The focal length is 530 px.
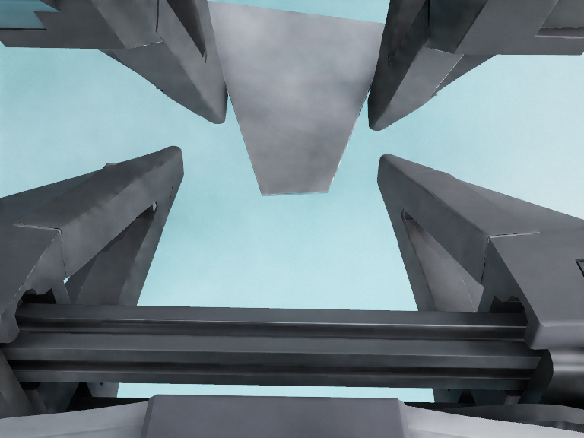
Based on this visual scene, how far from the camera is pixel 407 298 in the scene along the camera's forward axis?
239mm

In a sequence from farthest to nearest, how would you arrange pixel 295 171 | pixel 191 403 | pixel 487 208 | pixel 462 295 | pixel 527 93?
pixel 527 93 > pixel 295 171 > pixel 462 295 > pixel 487 208 > pixel 191 403

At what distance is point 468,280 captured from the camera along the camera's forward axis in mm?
140

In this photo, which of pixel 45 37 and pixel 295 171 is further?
pixel 295 171

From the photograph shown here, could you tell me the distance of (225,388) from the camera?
0.763 ft

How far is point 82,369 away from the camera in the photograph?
9.2 centimetres

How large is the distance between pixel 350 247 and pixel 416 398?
7.1 cm

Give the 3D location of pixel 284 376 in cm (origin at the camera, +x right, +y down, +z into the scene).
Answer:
(-0.1, 2.8, 9.3)

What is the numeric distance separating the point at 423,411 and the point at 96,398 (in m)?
0.078

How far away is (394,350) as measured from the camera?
0.294 feet

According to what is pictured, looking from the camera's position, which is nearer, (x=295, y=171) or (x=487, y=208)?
(x=487, y=208)

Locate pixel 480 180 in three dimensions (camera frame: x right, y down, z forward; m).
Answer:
(0.088, -0.018, 0.249)

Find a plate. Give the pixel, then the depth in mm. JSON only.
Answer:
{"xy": [297, 96], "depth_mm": 169}

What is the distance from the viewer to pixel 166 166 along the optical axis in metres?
0.154

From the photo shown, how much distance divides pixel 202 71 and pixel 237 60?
0.026 metres

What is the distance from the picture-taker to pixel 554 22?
9.3 centimetres

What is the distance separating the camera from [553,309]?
8.5cm

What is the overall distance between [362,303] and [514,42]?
6.25 inches
